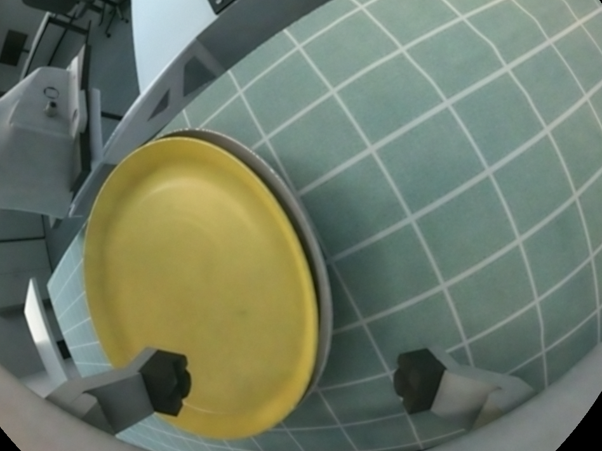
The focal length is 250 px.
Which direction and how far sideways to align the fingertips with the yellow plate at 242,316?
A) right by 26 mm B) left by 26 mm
B)
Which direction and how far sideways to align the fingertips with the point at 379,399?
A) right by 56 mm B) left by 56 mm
A)
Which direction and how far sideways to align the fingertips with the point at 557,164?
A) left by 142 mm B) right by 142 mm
B)
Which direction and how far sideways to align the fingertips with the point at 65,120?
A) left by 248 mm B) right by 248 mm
A)
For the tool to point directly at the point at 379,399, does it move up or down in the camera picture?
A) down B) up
A)
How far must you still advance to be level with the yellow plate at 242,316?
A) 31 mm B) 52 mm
B)
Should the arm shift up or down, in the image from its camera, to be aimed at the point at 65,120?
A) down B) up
B)
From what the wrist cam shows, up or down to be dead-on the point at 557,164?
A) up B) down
A)
